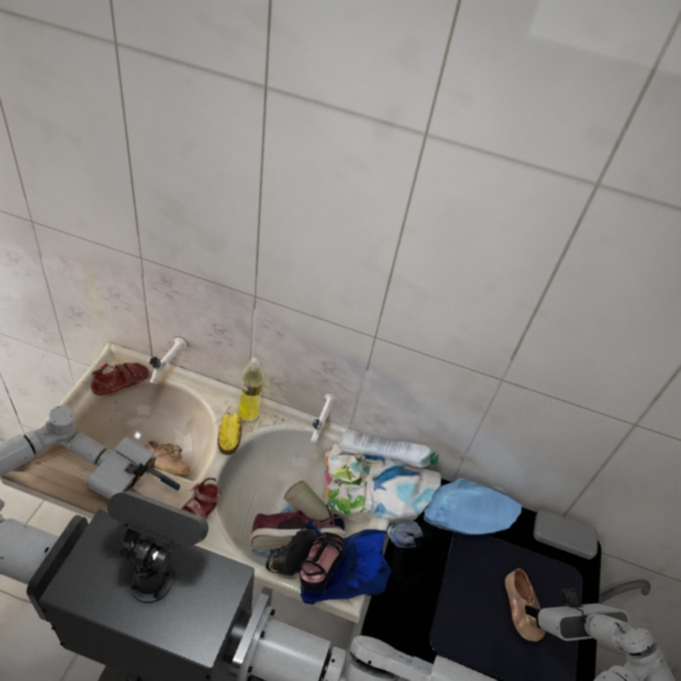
How far away from the viewer does the yellow scrub brush at pixel (230, 434) sit, in metres? Round it.
1.8
Is distance camera to the royal blue cloth at pixel (363, 559) smaller than 2 meters?
yes
Report the depth value at the light blue cloth at pixel (449, 508). Use metres. Round it.
1.8
